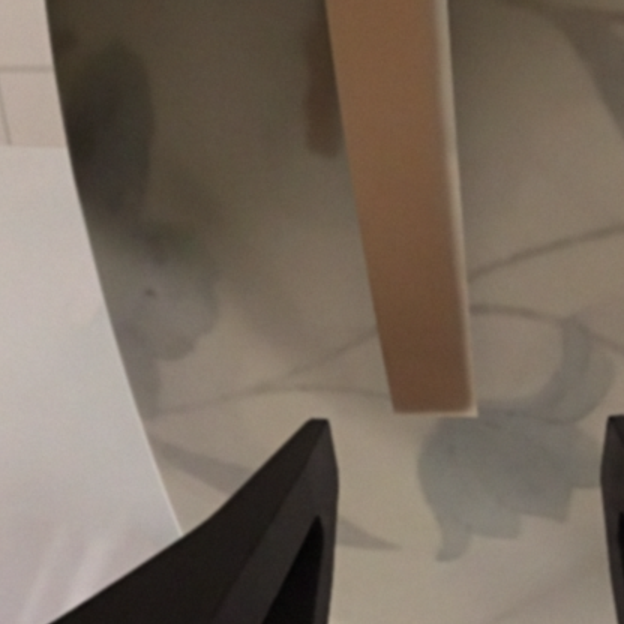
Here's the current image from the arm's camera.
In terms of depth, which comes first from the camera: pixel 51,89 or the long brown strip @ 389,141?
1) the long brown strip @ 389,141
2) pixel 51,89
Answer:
1
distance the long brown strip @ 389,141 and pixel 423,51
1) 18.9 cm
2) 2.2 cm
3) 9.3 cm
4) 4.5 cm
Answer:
2
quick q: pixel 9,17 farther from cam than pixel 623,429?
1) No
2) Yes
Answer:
2
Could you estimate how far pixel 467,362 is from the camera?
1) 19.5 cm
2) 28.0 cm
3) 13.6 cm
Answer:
1
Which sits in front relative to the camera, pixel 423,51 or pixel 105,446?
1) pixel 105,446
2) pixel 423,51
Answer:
2
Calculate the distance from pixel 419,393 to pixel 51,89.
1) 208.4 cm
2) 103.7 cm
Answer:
2
